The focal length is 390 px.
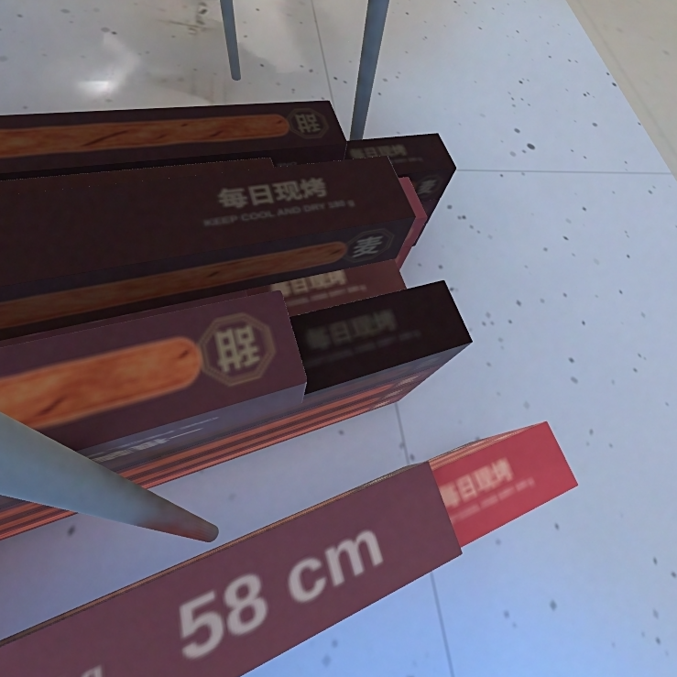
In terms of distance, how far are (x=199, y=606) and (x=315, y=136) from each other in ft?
1.165

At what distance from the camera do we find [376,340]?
29.6 cm

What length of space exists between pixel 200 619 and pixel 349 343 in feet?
0.571

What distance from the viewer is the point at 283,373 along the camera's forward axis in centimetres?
22.1

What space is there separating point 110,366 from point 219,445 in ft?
0.531

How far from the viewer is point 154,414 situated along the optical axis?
207mm

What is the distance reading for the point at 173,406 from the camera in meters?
0.209

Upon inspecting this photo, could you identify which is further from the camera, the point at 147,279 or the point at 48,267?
the point at 147,279

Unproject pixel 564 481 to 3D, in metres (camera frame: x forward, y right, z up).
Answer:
(0.334, 0.200, -0.123)

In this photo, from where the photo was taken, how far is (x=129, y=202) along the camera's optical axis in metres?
0.245

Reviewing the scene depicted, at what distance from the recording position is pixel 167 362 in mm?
216

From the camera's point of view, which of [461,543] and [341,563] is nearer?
[341,563]

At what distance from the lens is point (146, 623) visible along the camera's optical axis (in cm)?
23.0

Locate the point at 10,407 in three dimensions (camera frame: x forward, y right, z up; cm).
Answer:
(20.2, -14.4, -2.8)

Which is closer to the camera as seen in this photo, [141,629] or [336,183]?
[141,629]

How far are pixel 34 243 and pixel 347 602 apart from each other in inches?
10.27

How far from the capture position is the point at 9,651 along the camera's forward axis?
0.729ft

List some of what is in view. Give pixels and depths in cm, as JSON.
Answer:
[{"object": "long carton", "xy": [334, 414], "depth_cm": 42.5}]
